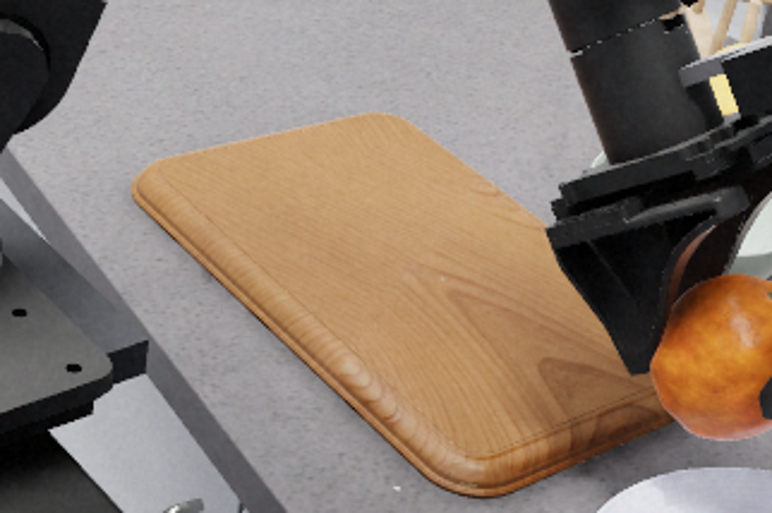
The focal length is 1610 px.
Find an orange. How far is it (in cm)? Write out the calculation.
Pixel: (698, 370)
Edges: (702, 438), (748, 275)
Span in pixels = √((748 - 702)² + (438 - 275)²) = 169 px
Physical span ≈ 8.0 cm
Depth = focal length · physical span / span in pixels = 1610 · 8.0 / 169 = 76.2 cm
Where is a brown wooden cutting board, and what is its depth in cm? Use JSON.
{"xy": [531, 401], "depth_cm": 87.1}
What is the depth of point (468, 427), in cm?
84.3
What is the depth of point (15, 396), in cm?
59.1
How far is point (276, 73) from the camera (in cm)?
118.0
